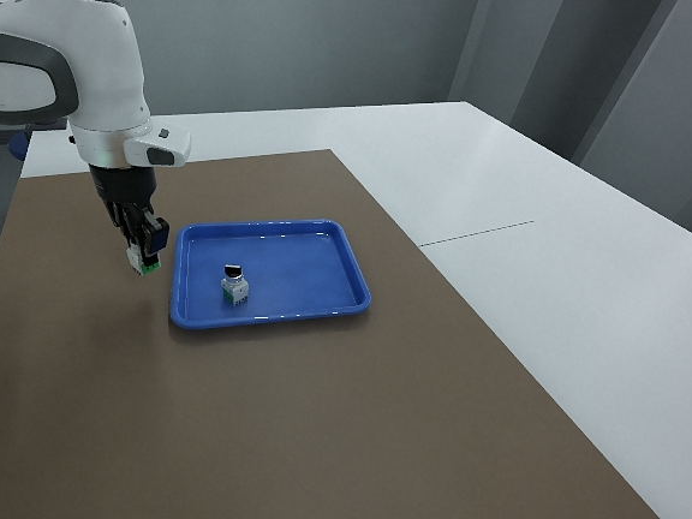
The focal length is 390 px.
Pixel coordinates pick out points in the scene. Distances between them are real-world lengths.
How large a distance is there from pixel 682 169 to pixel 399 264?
4.720 ft

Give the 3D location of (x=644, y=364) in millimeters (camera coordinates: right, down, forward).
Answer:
(515, 182, 710)

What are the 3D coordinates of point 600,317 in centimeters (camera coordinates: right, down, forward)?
(48.8, 11.2, 78.5)

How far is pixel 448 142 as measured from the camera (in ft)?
4.423

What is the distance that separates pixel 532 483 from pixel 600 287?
50.5cm

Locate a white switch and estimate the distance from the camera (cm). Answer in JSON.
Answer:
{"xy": [132, 251], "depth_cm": 57.4}

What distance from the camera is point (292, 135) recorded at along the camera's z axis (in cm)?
121.5

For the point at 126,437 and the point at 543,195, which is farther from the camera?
the point at 543,195

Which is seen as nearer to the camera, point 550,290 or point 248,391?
point 248,391

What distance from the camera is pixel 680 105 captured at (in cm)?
153.9

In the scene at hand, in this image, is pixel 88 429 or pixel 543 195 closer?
pixel 88 429

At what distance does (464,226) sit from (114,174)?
2.474 ft

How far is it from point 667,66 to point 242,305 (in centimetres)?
183.7

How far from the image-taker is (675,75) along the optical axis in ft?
5.035

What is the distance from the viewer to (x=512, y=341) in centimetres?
70.1

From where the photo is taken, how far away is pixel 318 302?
69.3 centimetres

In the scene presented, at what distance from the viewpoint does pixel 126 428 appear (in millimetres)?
480

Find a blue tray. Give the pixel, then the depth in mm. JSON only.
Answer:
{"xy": [306, 266], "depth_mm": 760}

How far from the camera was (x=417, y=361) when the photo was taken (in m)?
0.634
